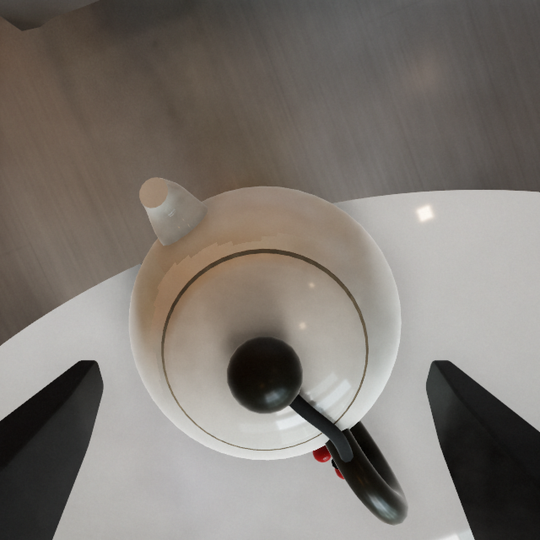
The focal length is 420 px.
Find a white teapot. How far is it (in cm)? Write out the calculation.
Location: (304, 232)
Edges: (265, 459), (285, 188)
Size in the image = √((285 - 265)² + (459 - 188)²) = 272 px
Actual size ≈ 7.1 cm
Depth = focal length · actual size / size in the image = 420 · 7.1 / 272 = 11.0 cm
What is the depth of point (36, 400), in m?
0.09
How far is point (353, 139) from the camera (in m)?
0.88
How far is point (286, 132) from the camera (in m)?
0.87
